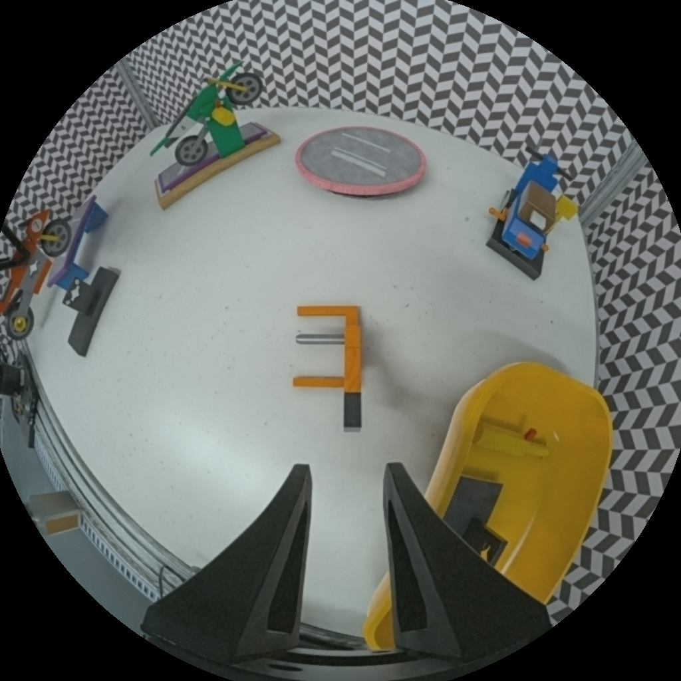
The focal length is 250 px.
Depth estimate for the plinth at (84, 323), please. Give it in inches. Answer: 7.9
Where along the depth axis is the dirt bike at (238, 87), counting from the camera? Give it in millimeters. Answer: 178
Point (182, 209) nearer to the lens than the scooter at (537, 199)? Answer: No.
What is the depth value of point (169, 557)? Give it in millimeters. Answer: 141
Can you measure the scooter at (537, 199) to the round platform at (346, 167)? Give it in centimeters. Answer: 19.8
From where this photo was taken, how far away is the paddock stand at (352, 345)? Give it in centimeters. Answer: 15.6
